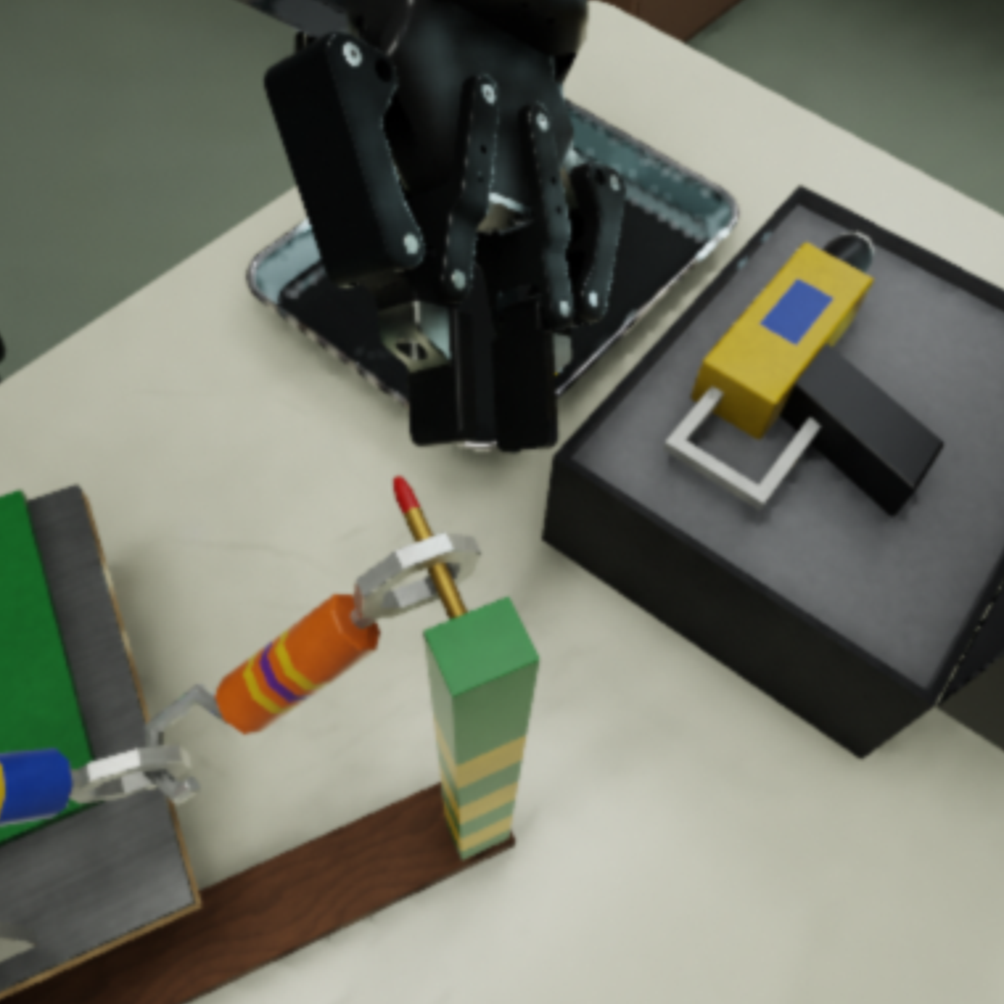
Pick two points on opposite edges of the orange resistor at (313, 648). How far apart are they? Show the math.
Actual size: about 1.7 cm
Endpoints: (296, 622), (335, 680)
Size in the image = sqrt((335 - 296)^2 + (680 - 622)^2) = 70 px
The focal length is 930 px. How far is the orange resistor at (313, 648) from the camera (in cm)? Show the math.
Distance = focal length * actual size / size in the image = 930 * 1.7 / 70 = 22.6 cm
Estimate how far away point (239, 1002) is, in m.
0.338
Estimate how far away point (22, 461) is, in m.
0.447
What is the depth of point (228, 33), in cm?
176.8
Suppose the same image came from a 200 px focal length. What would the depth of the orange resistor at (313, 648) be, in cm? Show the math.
Distance = focal length * actual size / size in the image = 200 * 1.7 / 70 = 4.9 cm
